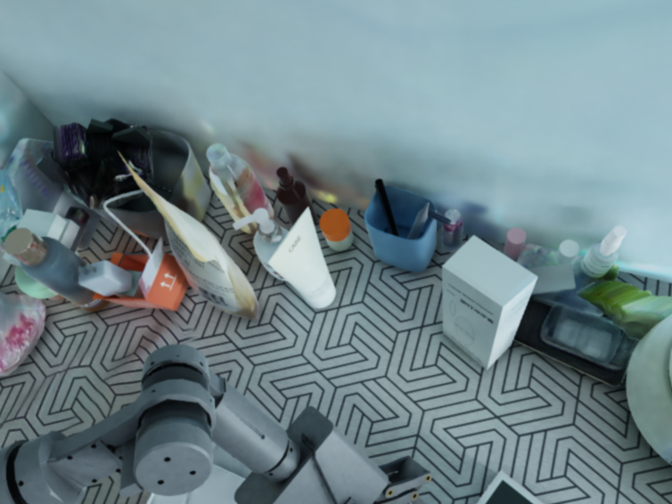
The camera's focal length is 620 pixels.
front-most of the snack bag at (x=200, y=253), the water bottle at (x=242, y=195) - The snack bag
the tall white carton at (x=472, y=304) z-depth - 59.3 centimetres
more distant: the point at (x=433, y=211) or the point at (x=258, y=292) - The point at (x=258, y=292)
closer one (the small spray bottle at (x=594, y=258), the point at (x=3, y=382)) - The small spray bottle at (x=594, y=258)
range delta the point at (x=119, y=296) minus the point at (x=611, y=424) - 12.6 centimetres
